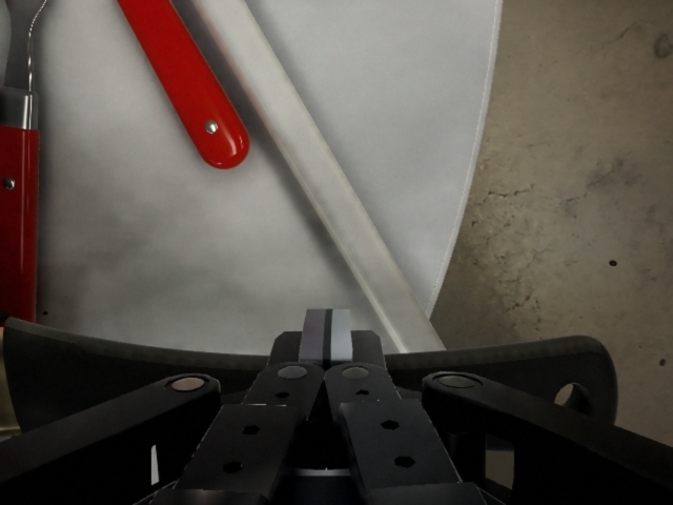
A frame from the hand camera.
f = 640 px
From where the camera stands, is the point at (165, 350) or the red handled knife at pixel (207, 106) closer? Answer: The point at (165, 350)
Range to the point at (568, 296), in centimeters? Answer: Roughly 102.3 centimeters
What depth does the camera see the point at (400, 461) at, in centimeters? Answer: Roughly 8.2 centimeters
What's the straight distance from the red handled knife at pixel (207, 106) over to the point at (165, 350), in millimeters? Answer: Roughly 88 millimeters
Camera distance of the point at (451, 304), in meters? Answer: Roughly 1.025 meters
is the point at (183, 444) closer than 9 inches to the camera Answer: Yes
